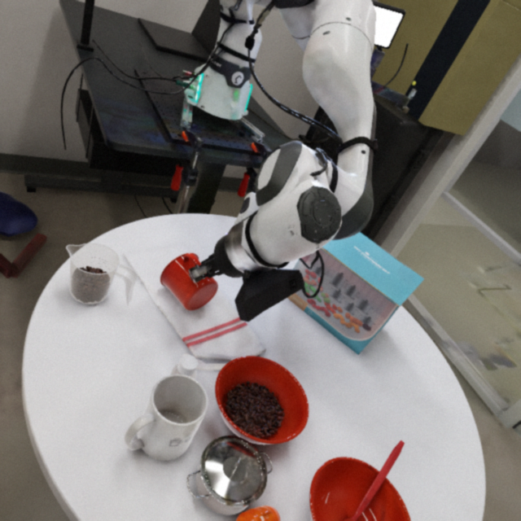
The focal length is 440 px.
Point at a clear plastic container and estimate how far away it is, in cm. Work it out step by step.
Location: (90, 284)
Edges: (70, 272), (136, 275)
Size in pixels = sqrt((136 - 70)^2 + (275 - 272)^2) = 66 px
Real size: about 11.1 cm
Distance from the camera = focal length * real size / size in pixels = 440 * 11.1 / 66 = 74.0 cm
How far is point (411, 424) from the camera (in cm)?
86.0
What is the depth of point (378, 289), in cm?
87.8
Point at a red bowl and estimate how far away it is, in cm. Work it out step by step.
Location: (252, 365)
Edges: (247, 355), (276, 443)
Size in pixels = sqrt((276 - 247)^2 + (443 - 355)^2) = 93 px
Real size: about 15.8 cm
Distance from the camera = focal length * real size / size in pixels = 440 * 15.8 / 93 = 74.8 cm
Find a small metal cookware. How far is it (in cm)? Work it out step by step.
Location: (234, 479)
Edges: (234, 435), (234, 507)
Size in pixels = 507 - 435 = 72 px
Real size: about 9.9 cm
Distance from the camera = focal length * real size / size in pixels = 440 * 9.9 / 72 = 60.5 cm
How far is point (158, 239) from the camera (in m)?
1.011
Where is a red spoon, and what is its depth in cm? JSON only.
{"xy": [361, 506], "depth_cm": 64.9}
